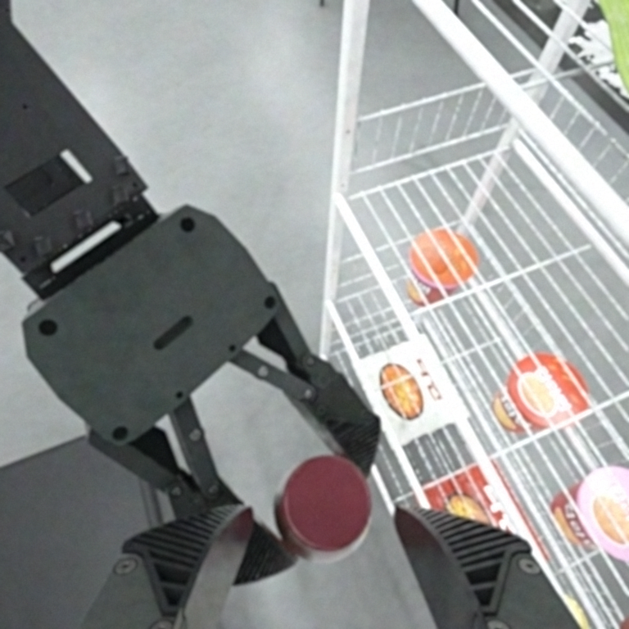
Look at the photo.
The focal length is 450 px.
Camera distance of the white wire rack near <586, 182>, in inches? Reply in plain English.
Measured from the camera, the white wire rack near <586, 182> is 7.8 inches away.

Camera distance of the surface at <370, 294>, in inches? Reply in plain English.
Measured from the camera, the surface at <370, 294> is 45.5 inches away.

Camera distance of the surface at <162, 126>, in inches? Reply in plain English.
Measured from the camera, the surface at <162, 126> is 56.0 inches away.

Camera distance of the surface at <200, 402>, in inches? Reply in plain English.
Measured from the camera, the surface at <200, 402> is 40.6 inches away.

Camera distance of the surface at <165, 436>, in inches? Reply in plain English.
Measured from the camera, the surface at <165, 436> is 7.0 inches away.

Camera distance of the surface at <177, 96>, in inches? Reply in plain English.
Measured from the camera, the surface at <177, 96> is 58.5 inches away.

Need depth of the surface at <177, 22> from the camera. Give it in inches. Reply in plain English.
The camera sees the surface at <177, 22> at a depth of 65.5 inches.

